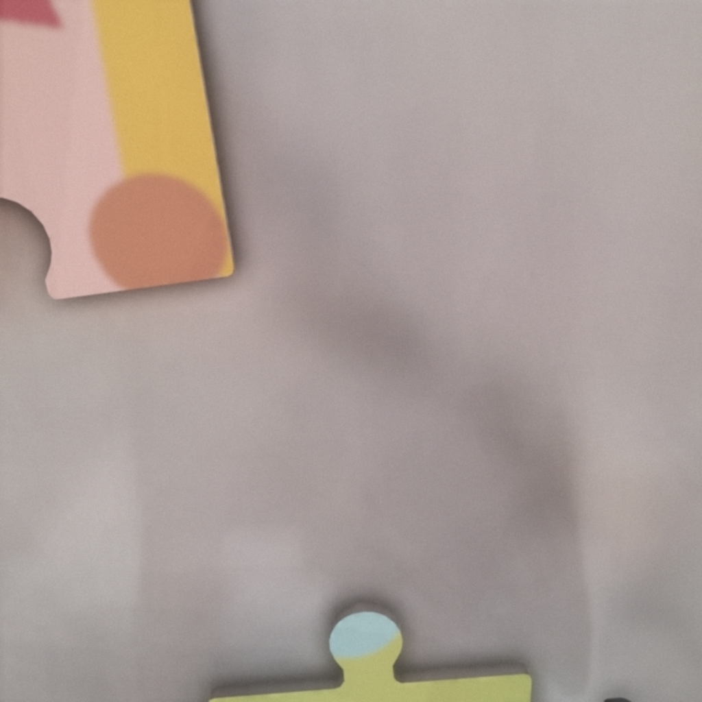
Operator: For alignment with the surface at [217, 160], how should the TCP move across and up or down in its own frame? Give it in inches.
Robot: Shift 0.7 inches left and 3.1 inches up.
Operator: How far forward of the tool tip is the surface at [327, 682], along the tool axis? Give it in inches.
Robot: About 0.2 inches.
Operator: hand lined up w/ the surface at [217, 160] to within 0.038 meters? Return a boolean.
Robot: false
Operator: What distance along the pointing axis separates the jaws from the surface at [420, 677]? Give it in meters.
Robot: That'd be 0.005 meters.
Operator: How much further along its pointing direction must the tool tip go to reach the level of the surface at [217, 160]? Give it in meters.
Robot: 0.007 meters ahead.
